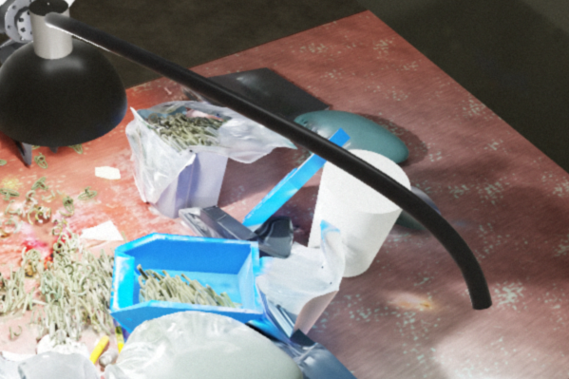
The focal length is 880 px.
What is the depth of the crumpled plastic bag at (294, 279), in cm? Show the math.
True size ≈ 14.5 cm
Endpoints: (266, 318), (335, 226)
Size in pixels = sqrt((335 - 266)^2 + (318 - 226)^2) = 115 px
Depth = focal length * true size / size in pixels = 880 * 14.5 / 115 = 111.0 cm
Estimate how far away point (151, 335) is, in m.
1.00
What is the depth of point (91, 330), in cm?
111.4
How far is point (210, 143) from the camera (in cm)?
123.0
